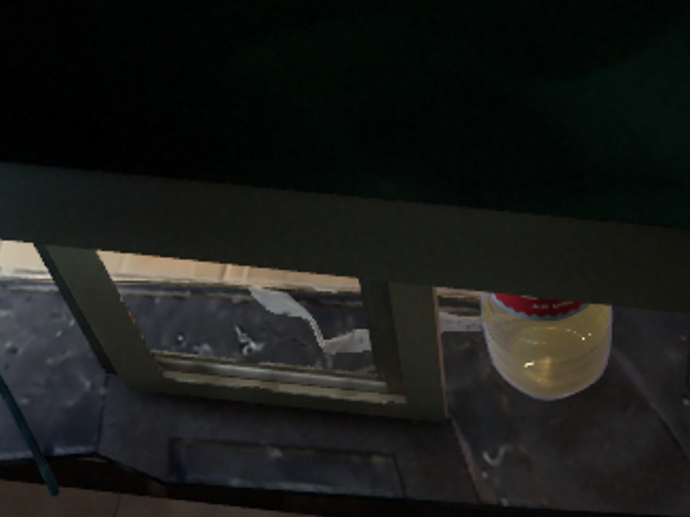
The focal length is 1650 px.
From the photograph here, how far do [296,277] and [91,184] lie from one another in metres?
0.41

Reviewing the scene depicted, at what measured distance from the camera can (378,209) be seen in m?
0.96

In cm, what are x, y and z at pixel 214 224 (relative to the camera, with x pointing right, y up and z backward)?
(-7.9, 2.0, -99.6)

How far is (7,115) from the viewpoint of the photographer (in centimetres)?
95.9

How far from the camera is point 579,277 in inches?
38.33

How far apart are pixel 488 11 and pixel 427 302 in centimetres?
28.7

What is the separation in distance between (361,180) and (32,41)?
0.20 m

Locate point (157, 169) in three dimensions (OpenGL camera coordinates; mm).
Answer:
(-111, 52, -971)

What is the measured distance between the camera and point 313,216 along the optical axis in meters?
0.97

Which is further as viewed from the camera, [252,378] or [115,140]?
[252,378]

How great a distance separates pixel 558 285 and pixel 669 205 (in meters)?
0.10

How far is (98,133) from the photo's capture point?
0.96m

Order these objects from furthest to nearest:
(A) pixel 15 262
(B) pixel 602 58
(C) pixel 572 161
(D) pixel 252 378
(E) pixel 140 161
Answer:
(A) pixel 15 262, (D) pixel 252 378, (E) pixel 140 161, (C) pixel 572 161, (B) pixel 602 58

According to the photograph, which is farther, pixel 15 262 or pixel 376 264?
pixel 15 262

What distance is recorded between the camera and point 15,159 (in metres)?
0.99

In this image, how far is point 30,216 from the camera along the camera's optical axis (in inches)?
40.19

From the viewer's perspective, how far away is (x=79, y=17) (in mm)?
892

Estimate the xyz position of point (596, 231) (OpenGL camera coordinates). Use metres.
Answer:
(0.143, 0.016, -0.942)

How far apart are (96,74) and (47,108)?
1.77 inches

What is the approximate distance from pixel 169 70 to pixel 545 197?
0.22m

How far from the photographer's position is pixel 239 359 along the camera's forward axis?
1.29 metres

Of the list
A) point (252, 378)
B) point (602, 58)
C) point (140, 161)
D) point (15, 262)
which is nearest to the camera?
point (602, 58)

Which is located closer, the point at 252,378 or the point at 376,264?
the point at 376,264
